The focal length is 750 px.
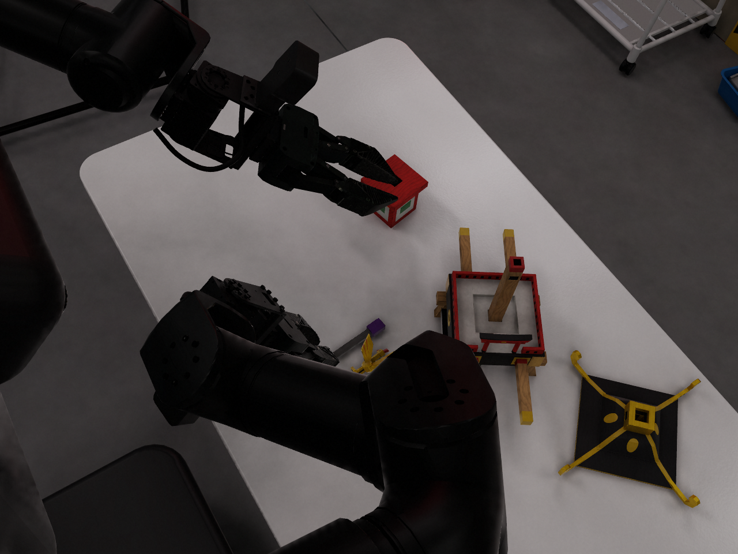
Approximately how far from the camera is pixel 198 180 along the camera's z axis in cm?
114.9

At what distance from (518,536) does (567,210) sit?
1417mm

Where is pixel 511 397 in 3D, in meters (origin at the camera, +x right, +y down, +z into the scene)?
(0.189, 0.160, 0.993)

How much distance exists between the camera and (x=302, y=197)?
1.144 m

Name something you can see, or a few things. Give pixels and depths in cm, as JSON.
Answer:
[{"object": "roof", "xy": [642, 433], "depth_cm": 93.4}, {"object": "pillar", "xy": [507, 287], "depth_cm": 88.7}, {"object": "rack", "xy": [612, 16], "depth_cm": 249.1}, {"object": "pole", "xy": [526, 410], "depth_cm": 90.8}, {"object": "toy", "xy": [373, 327], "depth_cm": 102.3}]

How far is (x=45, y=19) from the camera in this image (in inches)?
29.04

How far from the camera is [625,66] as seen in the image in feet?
8.012

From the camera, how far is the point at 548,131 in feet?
7.617

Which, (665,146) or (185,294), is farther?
(665,146)

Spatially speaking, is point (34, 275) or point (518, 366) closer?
point (34, 275)

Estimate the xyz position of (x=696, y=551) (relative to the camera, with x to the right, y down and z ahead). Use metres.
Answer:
(0.395, 0.331, 0.904)

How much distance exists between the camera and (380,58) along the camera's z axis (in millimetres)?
1304

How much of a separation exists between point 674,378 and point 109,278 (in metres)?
1.451

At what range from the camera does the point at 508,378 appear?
1007 millimetres

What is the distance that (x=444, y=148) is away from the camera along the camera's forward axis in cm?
120.8

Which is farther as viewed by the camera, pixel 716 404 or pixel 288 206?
pixel 288 206

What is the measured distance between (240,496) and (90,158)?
87.0 cm

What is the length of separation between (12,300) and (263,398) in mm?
311
